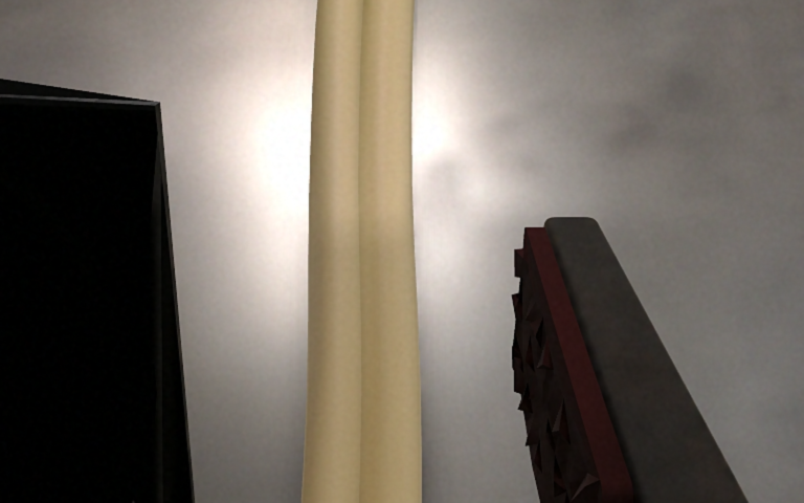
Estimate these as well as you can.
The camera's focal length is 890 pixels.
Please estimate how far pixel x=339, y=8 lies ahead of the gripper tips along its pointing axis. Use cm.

10.1 cm

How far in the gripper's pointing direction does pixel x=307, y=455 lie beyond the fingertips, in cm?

3.3 cm

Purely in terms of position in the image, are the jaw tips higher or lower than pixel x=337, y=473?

higher

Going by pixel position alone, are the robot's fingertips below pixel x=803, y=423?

no

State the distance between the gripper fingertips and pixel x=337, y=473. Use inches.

2.2 in

